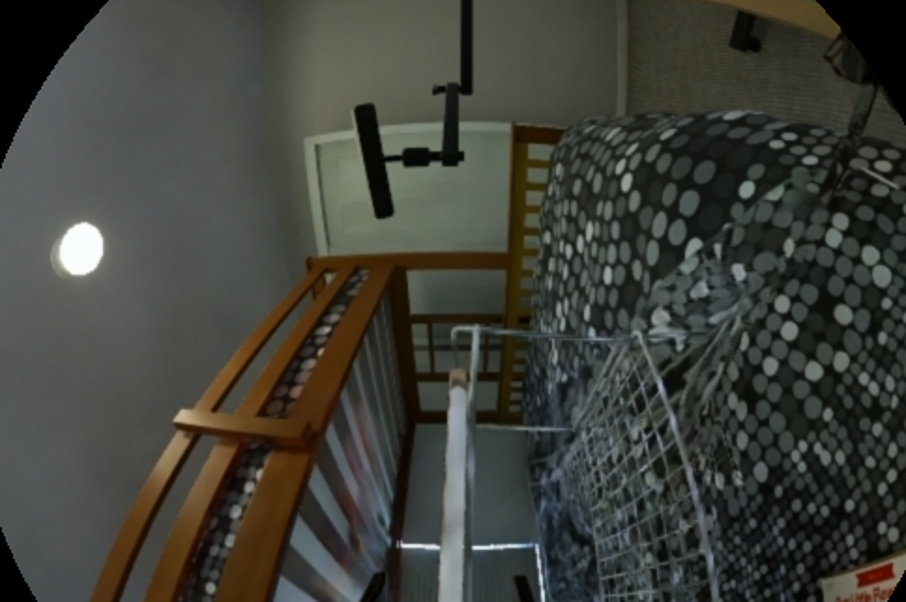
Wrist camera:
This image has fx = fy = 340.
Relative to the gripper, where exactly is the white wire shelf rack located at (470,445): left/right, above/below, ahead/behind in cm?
1.3 centimetres to the right, 5.1 centimetres up and 12.0 centimetres forward.
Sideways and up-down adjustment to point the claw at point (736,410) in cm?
33.2 centimetres to the right and 5.9 centimetres up.
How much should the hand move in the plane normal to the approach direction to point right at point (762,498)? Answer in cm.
33.3 centimetres to the right and 3.7 centimetres down.
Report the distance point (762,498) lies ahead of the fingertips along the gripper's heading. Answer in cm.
11.2 centimetres.
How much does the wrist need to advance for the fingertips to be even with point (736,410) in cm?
16.9 centimetres.
